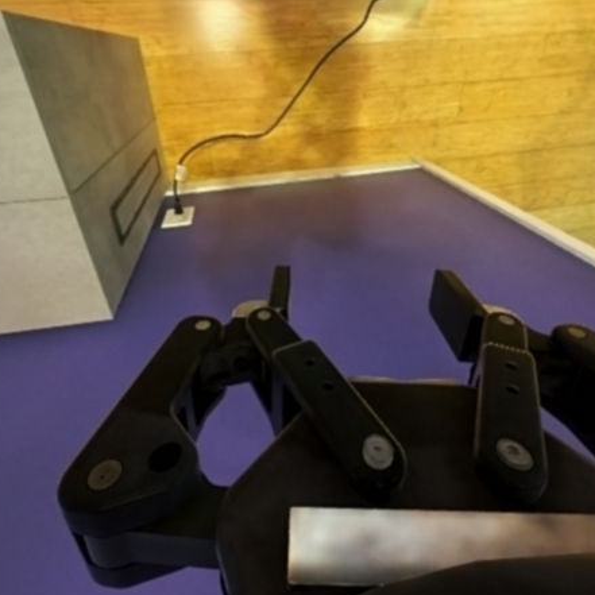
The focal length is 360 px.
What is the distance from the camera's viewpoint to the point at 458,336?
0.450ft

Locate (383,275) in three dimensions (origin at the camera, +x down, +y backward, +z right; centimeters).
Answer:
(-5.0, -70.9, 17.3)

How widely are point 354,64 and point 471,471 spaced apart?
1321mm

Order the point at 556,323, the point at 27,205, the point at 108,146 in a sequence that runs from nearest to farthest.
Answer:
the point at 27,205 → the point at 556,323 → the point at 108,146

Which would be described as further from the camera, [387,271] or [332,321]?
[387,271]

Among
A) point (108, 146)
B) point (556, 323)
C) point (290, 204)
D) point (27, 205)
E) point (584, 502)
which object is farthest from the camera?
point (290, 204)

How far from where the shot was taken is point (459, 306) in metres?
0.135

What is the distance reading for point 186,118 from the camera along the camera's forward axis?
1.119 meters

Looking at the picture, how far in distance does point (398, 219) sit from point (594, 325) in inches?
18.87

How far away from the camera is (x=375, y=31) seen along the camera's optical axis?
105.7 centimetres

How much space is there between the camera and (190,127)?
1.138 meters

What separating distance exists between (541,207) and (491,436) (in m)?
1.885

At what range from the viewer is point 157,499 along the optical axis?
0.069 meters

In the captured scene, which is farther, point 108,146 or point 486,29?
point 486,29

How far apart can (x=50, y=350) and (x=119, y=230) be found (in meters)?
0.241

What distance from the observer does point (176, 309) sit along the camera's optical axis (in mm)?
666

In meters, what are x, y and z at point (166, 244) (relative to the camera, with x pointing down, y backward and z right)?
(-0.139, -0.882, -0.322)

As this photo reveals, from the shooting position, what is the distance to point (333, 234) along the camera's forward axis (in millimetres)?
871

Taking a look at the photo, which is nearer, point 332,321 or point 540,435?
point 540,435

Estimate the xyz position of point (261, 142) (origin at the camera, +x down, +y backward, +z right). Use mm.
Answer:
(-553, -1202, -126)

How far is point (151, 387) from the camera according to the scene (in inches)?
3.50

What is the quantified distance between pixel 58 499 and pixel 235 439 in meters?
0.406

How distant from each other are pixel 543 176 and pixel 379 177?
822 mm
